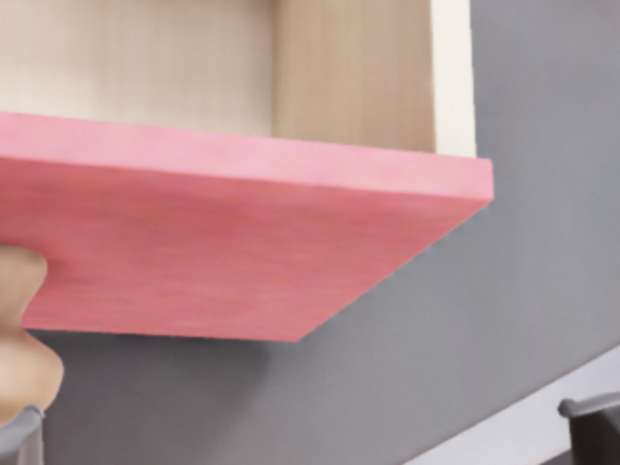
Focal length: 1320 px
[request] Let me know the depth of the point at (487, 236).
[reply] roughly 26.8cm
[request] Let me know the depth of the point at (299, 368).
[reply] roughly 24.9cm
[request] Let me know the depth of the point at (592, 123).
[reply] roughly 28.3cm
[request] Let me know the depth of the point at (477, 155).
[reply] roughly 27.3cm
